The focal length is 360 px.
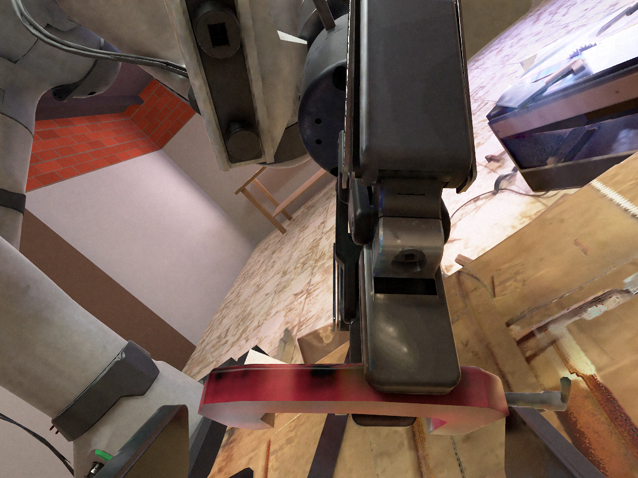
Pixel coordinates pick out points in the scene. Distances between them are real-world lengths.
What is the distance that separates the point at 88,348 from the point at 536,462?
48.8 centimetres

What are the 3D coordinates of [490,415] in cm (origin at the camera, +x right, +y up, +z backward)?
(4.5, -4.6, -9.1)

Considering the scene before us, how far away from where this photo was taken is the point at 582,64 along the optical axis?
39.13 inches

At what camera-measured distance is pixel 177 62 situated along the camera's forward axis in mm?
389

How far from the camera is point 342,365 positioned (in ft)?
0.278

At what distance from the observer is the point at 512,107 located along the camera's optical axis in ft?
3.905

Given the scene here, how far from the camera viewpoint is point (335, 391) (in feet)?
0.266

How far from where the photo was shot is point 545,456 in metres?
0.074

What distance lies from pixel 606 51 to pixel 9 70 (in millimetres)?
1355

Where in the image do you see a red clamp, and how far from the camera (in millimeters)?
(238,397), 83 millimeters

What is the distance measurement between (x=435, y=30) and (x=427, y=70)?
1.4 cm

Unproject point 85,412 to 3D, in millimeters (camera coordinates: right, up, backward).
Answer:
(-265, -198, -421)

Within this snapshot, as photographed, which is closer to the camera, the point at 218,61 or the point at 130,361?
the point at 218,61

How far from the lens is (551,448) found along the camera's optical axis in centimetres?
7.3

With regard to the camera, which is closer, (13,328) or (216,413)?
(216,413)

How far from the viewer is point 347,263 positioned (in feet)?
0.488

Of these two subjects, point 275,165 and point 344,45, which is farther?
point 275,165

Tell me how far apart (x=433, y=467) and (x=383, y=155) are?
7.70 inches
